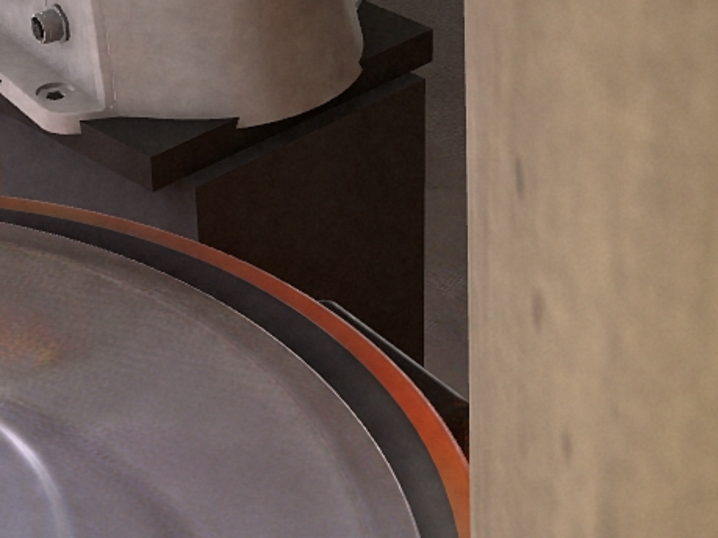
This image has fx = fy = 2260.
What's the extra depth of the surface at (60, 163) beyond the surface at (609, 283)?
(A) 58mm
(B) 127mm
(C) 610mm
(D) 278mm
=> C
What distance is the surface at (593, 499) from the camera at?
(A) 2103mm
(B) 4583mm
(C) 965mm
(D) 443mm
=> D
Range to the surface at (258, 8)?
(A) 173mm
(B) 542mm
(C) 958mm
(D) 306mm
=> C
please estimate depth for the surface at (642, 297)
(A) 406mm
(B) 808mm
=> A
